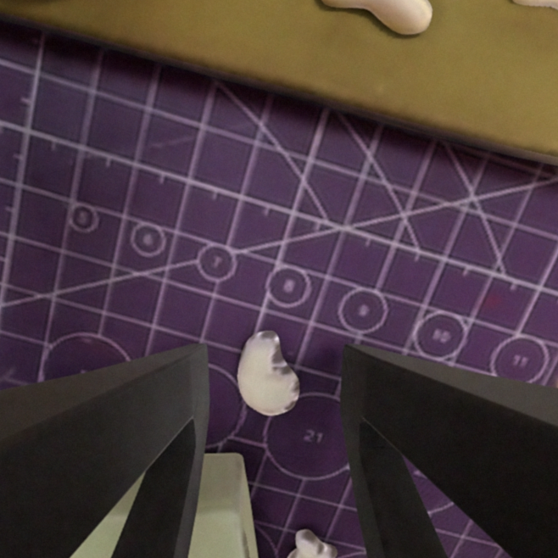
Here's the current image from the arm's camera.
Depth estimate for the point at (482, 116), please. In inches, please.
2.4
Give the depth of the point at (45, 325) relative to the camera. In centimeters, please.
7.8
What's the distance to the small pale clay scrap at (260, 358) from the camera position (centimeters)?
7.7
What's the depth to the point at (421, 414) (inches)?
1.6
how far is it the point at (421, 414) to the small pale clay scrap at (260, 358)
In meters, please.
0.042
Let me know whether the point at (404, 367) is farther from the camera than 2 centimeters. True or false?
true
